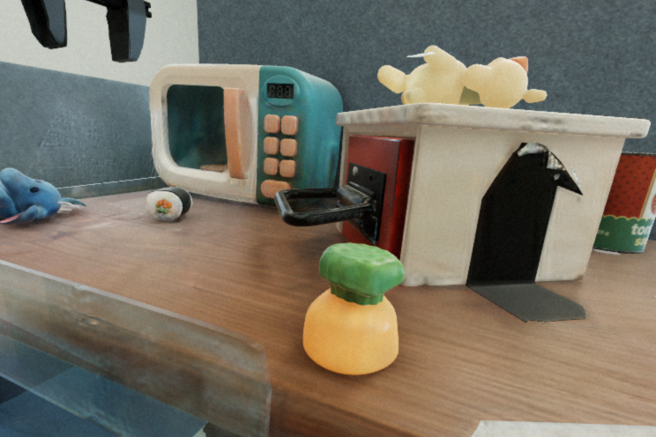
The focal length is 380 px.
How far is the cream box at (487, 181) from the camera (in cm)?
21.0
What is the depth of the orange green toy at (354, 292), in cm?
14.3
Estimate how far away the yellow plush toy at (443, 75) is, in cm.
20.4
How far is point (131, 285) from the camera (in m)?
0.209
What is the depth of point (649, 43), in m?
0.349
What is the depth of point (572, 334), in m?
0.181
